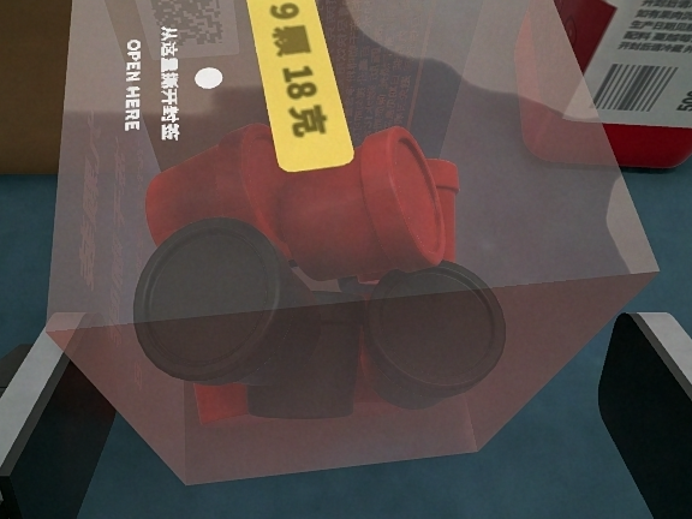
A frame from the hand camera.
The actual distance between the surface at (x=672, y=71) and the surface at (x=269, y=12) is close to 13.1 centimeters.
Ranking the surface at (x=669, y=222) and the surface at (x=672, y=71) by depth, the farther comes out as the surface at (x=669, y=222).
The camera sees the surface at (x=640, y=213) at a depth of 22.6 centimeters.
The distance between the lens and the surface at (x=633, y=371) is 10.8 centimeters.
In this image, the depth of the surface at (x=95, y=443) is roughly 10.7 centimeters.
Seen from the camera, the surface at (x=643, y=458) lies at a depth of 10.5 centimeters.
